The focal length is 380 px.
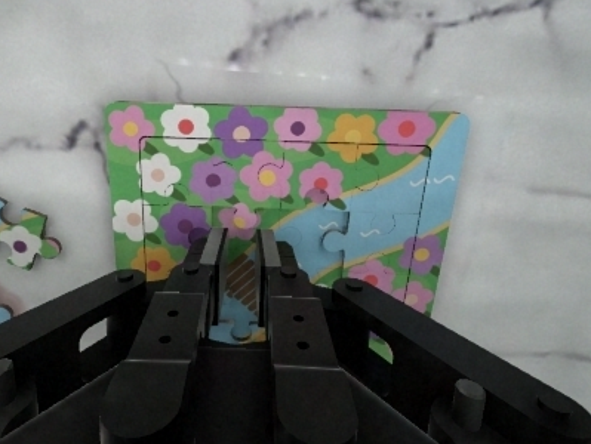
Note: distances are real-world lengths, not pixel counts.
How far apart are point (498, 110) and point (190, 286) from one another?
14.3 centimetres

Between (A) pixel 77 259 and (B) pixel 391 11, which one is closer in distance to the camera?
(B) pixel 391 11

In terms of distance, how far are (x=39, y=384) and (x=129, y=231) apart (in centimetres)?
8.8

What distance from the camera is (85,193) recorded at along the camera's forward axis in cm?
15.9

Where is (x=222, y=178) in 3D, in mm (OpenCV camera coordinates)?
(-33, -21, 157)

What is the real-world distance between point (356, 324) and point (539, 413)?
4.3cm

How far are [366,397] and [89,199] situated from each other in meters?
0.141

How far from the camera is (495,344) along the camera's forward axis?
0.724 ft

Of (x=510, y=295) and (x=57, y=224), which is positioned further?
(x=510, y=295)

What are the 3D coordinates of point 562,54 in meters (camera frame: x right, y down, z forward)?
(0.102, -0.069, 0.158)

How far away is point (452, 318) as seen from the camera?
21.1 cm

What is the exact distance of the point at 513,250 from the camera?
0.649 ft

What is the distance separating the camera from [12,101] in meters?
0.135

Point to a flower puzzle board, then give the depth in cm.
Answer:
[197,119], 14.5 cm

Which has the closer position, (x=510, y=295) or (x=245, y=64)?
(x=245, y=64)

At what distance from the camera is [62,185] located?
0.513ft

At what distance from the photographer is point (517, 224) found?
19.1 centimetres

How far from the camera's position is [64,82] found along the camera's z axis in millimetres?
136
